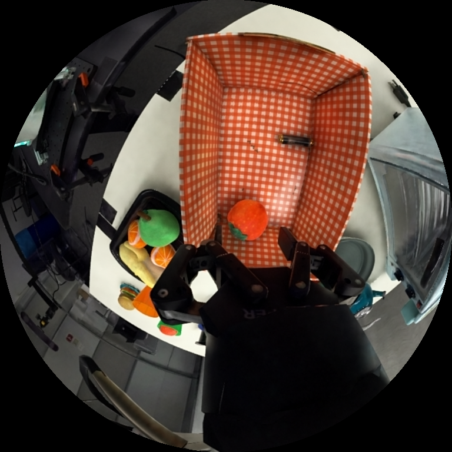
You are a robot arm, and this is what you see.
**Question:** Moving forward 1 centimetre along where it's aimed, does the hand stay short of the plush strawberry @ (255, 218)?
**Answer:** Yes.

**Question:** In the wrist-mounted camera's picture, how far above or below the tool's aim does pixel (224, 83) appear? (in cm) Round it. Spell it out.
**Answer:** Nineteen centimetres up.

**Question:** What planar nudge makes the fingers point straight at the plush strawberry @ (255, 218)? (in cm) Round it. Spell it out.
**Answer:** One centimetre to the right, then one centimetre up.

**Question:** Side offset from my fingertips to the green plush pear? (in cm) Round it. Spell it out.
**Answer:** Twelve centimetres to the left.

